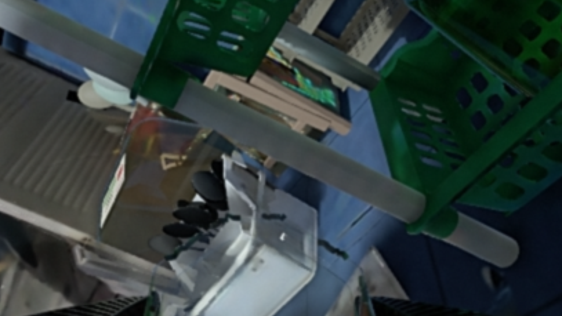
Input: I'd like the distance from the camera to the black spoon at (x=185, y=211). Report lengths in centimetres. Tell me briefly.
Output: Its depth is about 59.9 centimetres.
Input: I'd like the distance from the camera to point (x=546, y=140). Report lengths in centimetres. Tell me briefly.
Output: Its depth is about 27.5 centimetres.
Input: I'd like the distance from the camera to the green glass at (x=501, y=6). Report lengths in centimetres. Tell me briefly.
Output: Its depth is about 29.1 centimetres.
